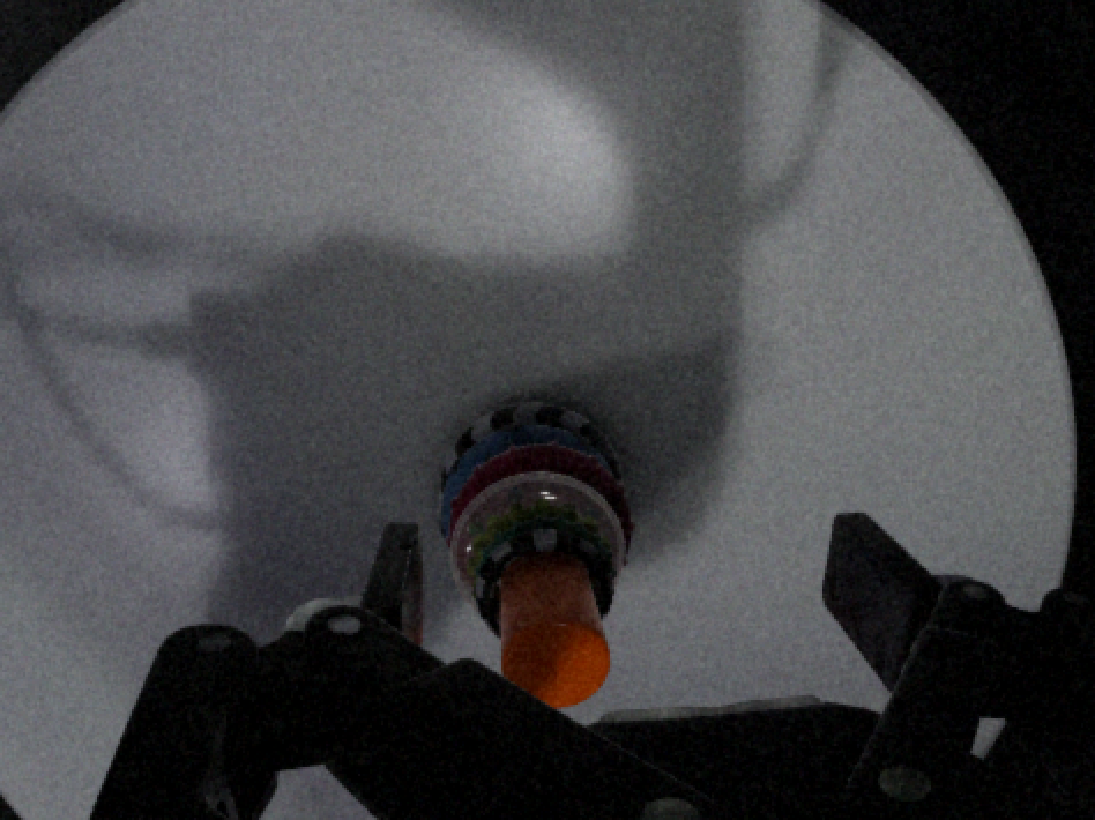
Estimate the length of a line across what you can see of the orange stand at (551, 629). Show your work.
True size ≈ 3.8 cm
Endpoints: (501, 629), (602, 629)
Size in the image = 602 − 501 = 101 px
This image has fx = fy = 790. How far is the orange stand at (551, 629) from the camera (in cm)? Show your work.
Depth = focal length × true size / size in the image = 790 × 3.8 / 101 = 29.7 cm
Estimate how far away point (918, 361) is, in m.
0.447
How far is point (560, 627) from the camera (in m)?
0.271
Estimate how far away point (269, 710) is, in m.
0.101
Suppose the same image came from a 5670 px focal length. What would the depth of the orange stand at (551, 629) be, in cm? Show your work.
Depth = focal length × true size / size in the image = 5670 × 3.8 / 101 = 213.3 cm
